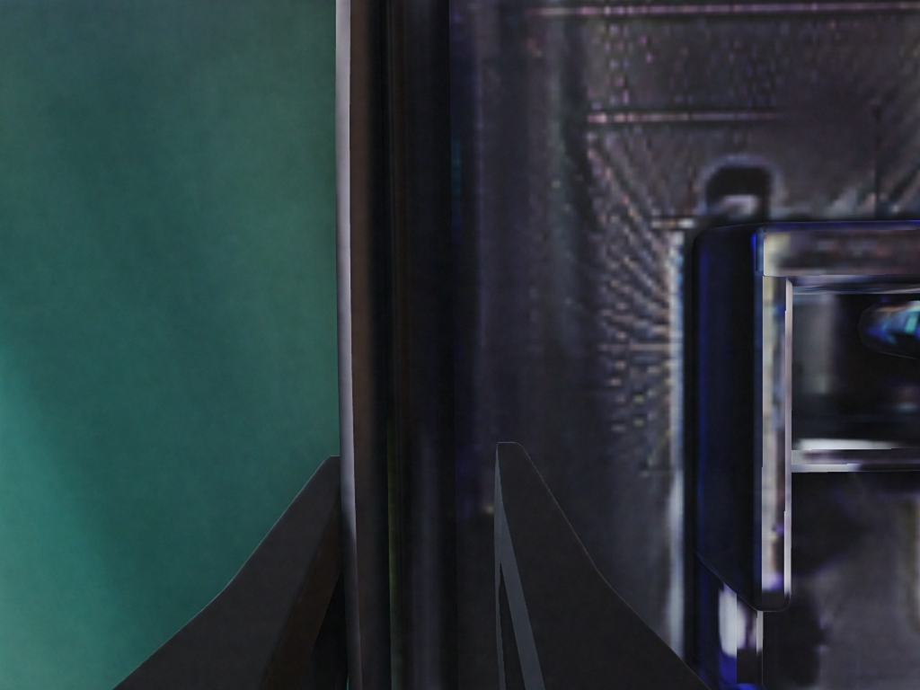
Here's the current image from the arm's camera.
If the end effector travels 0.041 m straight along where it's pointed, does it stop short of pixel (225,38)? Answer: yes
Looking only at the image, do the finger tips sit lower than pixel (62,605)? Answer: no
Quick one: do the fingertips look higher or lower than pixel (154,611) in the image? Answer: higher
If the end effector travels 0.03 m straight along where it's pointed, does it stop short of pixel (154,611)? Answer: no
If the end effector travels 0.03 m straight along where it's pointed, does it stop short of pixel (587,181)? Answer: yes
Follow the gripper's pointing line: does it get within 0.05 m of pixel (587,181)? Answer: yes
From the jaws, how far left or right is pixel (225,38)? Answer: left 0.037 m
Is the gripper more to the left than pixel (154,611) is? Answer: no
